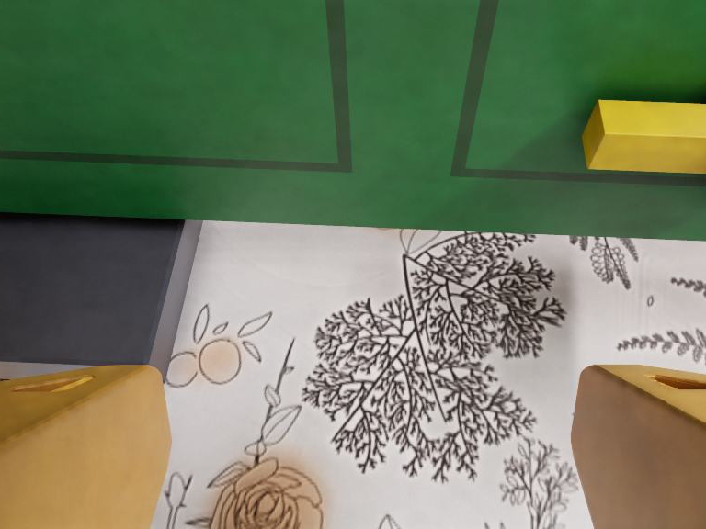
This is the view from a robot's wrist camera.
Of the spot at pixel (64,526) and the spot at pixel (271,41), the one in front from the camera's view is the spot at pixel (64,526).
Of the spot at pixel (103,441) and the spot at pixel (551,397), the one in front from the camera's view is the spot at pixel (103,441).
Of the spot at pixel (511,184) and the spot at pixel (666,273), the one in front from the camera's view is the spot at pixel (511,184).
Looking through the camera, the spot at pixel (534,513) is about 13.8 centimetres away.
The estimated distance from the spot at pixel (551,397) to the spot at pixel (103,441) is 12.1 centimetres.
